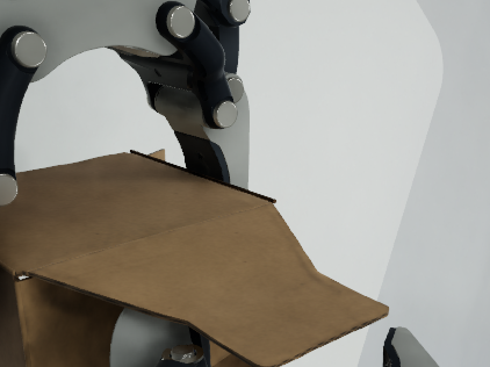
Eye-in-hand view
Before grasping the spot at pixel (x=43, y=81), what lateral and vertical alignment move is needed?
(A) right by 5 in, then down by 1 in
(B) left by 5 in, then up by 1 in
(C) left by 5 in, then down by 1 in
(D) right by 5 in, then up by 1 in
-> (B) left by 5 in, then up by 1 in
What advance is still needed to bring the fingertips level with the spot at pixel (x=119, y=62)?
(A) 3 in
(B) 7 in
(C) 11 in
(D) 4 in
-> (C) 11 in
gripper to the spot at pixel (x=173, y=33): go left or go right?
(A) left
(B) right
-> (A) left
Relative to my fingertips, how far to the side is the spot at pixel (x=119, y=62)?
(A) right by 4 in
(B) left by 4 in
-> (B) left by 4 in
Would the spot at pixel (x=43, y=81) remain out ahead of the end effector after it moves 5 in forward?
(A) No
(B) Yes
-> (B) Yes
To line the tool tip up with the spot at pixel (x=173, y=33), do you move up or down in the image?
(A) down
(B) up
-> (B) up
